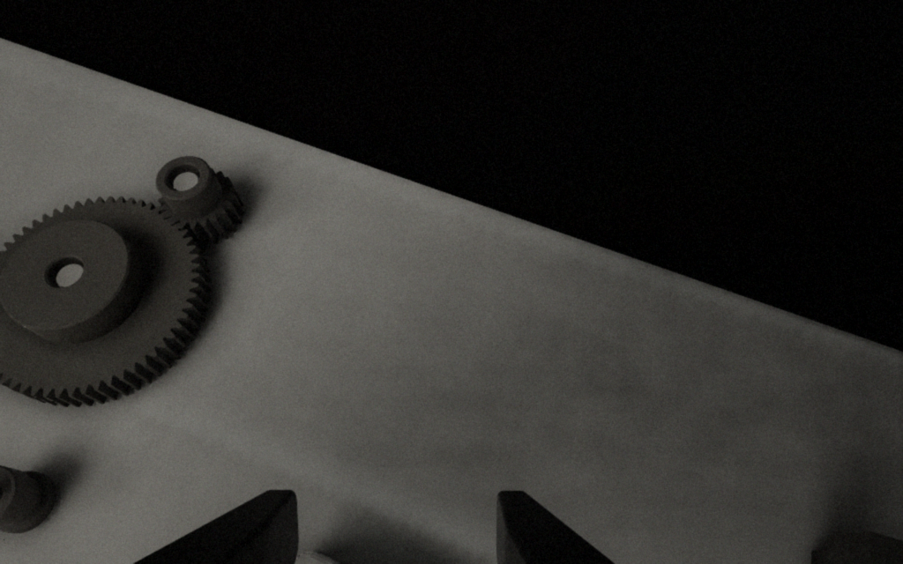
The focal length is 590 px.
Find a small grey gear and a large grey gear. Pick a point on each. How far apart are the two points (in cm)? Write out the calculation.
Small grey gear: pixel (218, 215), depth ≈ 17.9 cm
Large grey gear: pixel (50, 341), depth ≈ 15.9 cm
Difference in the image plane ≈ 5.2 cm
Depth difference = 17.9 − 15.9 = 2.0 cm
Straight-line distance = √(difference in the image plane² + depth difference²) = √(5.2² + 2.0²) = 5.6 cm
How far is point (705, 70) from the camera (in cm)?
23.1
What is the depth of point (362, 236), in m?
0.186
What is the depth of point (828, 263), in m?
0.193
